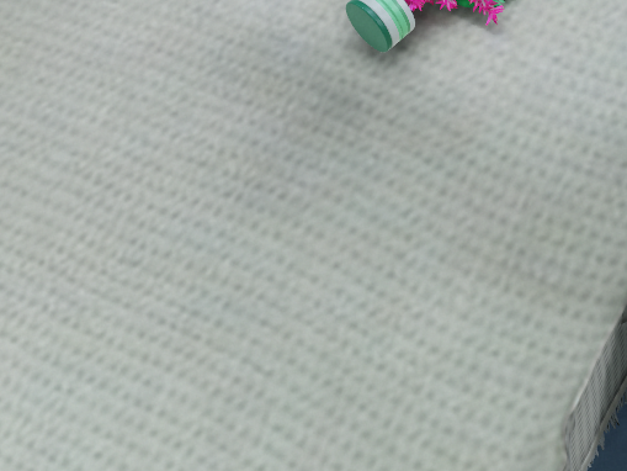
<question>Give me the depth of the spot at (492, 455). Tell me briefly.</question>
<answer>Estimated at 85.8 cm.</answer>
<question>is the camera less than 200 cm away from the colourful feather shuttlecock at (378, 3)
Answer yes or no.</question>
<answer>Yes</answer>
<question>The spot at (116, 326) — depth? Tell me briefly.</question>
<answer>Around 94.5 cm.</answer>
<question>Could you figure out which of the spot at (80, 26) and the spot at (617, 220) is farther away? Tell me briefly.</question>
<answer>the spot at (80, 26)</answer>
